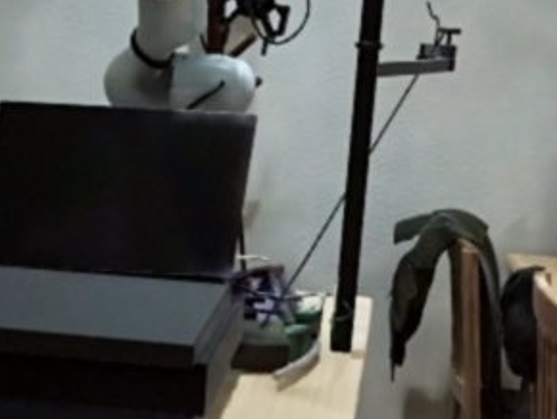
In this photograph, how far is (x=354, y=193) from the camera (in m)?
1.732

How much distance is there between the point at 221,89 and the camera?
192.6cm

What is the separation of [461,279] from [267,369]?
0.975 meters

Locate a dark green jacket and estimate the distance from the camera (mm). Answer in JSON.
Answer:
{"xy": [408, 291], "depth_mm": 2595}

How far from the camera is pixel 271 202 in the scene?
2.971 m

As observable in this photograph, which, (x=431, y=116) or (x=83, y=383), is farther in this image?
(x=431, y=116)

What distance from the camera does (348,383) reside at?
1.623m

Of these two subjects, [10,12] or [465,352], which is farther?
[10,12]

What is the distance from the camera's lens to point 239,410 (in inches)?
58.19

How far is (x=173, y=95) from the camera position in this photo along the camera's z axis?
1934mm

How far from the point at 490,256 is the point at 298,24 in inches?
29.11

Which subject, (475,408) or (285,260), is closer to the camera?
(475,408)

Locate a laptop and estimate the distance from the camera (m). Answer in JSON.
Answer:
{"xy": [133, 273], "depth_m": 1.579}

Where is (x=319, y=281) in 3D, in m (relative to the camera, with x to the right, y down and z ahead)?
(0.105, 0.184, 3.001)

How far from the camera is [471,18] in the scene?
288.3 cm

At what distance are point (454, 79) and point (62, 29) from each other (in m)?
0.973

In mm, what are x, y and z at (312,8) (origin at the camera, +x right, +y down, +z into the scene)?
(81, -487, 2889)

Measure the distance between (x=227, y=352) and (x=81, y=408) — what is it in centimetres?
22.4

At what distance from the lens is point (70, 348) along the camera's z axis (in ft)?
4.282
